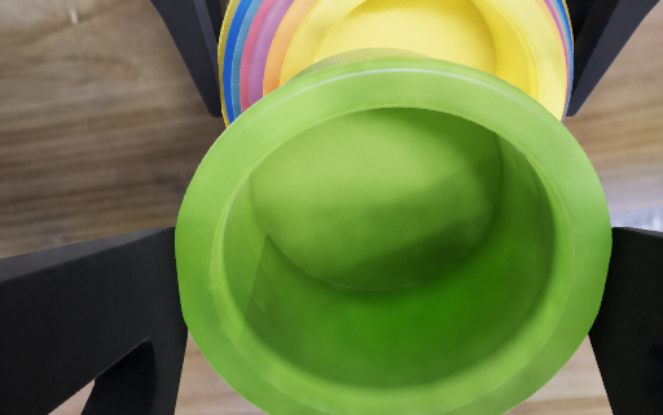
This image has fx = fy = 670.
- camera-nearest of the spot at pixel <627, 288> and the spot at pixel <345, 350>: The spot at pixel <627, 288>.
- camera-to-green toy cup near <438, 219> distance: 0.10 m.
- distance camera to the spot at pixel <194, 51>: 0.15 m.
